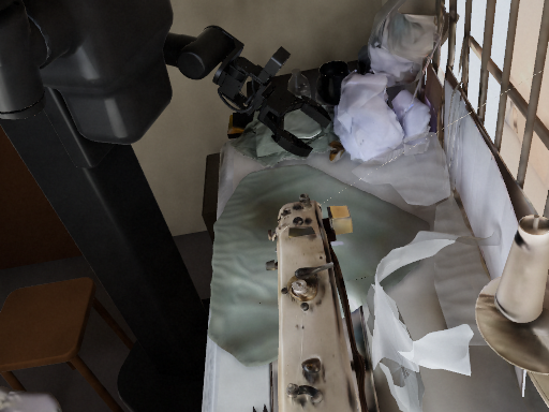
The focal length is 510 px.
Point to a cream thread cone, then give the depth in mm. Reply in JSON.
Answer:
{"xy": [532, 235], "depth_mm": 500}

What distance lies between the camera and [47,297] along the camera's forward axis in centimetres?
161.7

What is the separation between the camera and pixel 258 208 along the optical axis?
1272mm

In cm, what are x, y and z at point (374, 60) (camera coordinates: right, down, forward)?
(25.9, -37.5, 131.5)

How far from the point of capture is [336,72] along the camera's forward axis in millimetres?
1605

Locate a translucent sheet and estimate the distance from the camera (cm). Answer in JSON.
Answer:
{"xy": [420, 182], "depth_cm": 119.5}

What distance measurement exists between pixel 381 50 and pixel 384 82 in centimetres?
7.8

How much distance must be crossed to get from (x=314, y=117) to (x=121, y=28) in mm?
535

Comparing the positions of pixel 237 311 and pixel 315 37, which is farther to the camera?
pixel 315 37

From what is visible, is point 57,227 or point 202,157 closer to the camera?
point 202,157

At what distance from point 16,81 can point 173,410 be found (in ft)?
3.666

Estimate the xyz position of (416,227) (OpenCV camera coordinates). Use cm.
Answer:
(31.5, 4.9, 112.7)

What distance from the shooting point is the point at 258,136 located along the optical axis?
1453mm

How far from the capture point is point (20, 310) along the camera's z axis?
159.7 cm

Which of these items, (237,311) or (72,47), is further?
(237,311)

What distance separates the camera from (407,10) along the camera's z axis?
114.2 centimetres

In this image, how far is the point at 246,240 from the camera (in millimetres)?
1196

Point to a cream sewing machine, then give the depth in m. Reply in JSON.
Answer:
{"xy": [328, 367], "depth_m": 0.681}

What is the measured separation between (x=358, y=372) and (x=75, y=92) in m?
0.612

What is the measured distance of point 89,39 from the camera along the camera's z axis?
0.711 m
